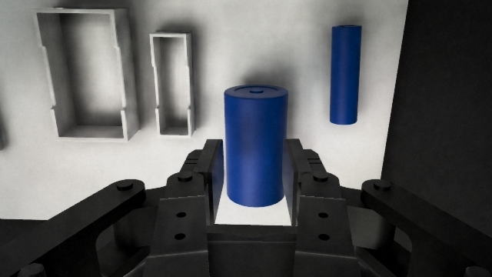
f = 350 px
Lining up the fingers on the thick blue cylinder seen at (x=259, y=121) means moving them 3 millimetres right and 15 millimetres up.
To line the gripper up with the thin blue cylinder seen at (x=342, y=83), it needs to move 45 millimetres right.
Along where the gripper points, the separation between its tips and the thin blue cylinder seen at (x=342, y=83) is 36 millimetres.
The three-part move needed to put the fingertips on point (x=472, y=113) is 126 millimetres right, 8 millimetres up and 56 millimetres forward.
Aiming the tool tip at point (x=410, y=170) without moving forward requires 96 millimetres right and 28 millimetres down.
